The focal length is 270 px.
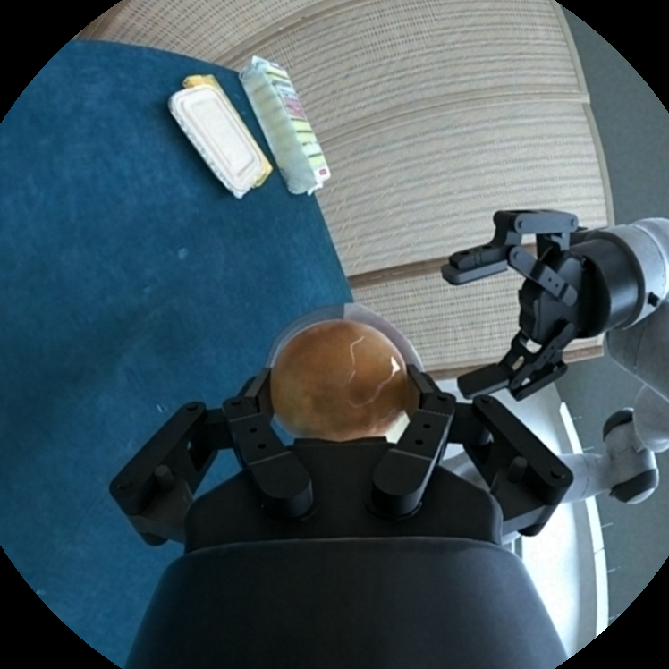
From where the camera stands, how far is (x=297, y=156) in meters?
0.465

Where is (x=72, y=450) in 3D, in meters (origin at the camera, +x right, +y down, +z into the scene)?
(-0.215, 0.095, 0.137)

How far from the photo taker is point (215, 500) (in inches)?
2.26

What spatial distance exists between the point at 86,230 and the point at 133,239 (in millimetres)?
56

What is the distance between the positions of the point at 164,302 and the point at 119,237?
0.284 ft

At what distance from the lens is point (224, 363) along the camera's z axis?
1.061 ft

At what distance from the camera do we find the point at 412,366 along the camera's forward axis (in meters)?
0.142

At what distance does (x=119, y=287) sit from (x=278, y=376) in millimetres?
205

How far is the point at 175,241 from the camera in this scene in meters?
0.270

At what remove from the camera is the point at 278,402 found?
0.129m

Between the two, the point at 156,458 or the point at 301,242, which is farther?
the point at 301,242

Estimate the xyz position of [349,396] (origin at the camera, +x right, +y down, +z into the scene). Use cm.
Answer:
(0.6, 2.7, 11.8)

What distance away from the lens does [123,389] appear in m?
0.197

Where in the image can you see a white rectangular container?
(223, 152)

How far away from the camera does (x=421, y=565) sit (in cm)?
2.1

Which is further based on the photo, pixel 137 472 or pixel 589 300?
pixel 589 300

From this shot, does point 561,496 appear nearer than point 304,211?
Yes

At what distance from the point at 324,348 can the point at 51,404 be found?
226 mm
